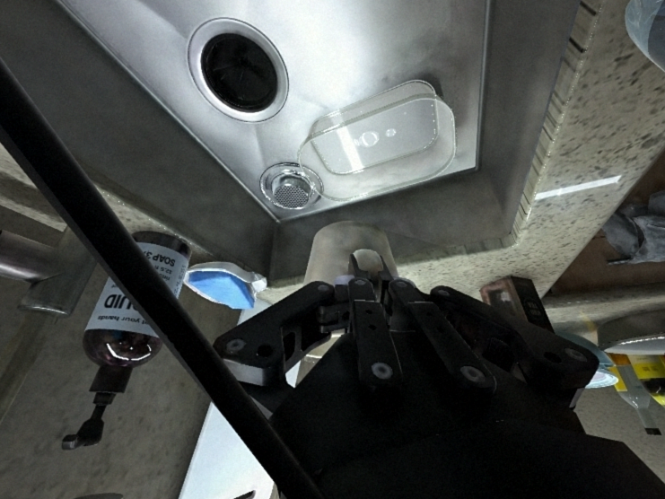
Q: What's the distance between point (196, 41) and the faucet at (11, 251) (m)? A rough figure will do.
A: 0.27 metres
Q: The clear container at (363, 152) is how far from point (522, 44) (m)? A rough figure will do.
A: 0.22 metres
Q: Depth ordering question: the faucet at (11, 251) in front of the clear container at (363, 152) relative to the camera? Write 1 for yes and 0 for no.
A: 1
